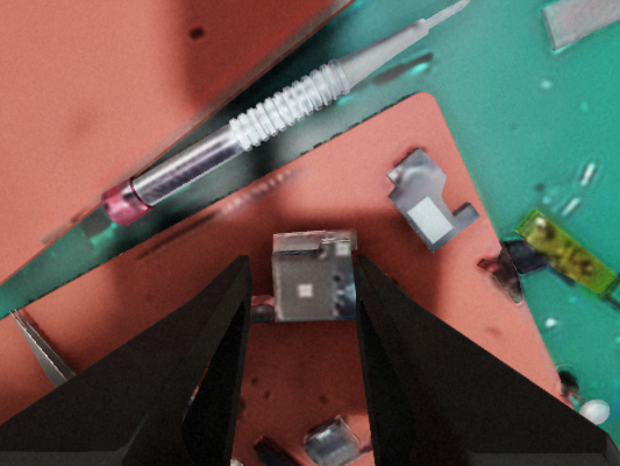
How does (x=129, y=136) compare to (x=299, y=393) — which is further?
(x=299, y=393)

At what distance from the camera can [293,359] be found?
0.437 ft

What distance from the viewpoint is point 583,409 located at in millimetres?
125

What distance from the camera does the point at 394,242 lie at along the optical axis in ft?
0.402

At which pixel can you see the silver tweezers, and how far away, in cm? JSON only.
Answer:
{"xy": [36, 341], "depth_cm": 12.4}

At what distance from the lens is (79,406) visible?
0.049 meters

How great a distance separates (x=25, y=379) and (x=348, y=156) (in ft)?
0.481

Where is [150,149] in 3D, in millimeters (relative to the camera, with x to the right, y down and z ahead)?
(-51, -27, 114)

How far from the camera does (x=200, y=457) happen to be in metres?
0.086

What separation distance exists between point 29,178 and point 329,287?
4.11 inches

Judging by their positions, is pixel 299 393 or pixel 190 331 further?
pixel 299 393

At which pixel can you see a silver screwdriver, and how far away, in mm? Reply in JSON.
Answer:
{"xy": [196, 157], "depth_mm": 109}

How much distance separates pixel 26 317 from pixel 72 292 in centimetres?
2.1

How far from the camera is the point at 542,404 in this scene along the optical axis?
49 millimetres

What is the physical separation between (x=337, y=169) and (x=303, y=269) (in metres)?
0.034

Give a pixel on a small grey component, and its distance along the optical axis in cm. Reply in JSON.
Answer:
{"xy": [340, 452], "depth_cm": 13.9}

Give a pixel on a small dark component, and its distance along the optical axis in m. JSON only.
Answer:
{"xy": [507, 280], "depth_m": 0.125}

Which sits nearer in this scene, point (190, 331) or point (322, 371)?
point (190, 331)

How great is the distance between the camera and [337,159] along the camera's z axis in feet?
0.378

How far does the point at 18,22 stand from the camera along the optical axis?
0.104 meters

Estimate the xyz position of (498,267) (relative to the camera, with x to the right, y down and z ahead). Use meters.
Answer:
(0.064, 0.012, 0.123)
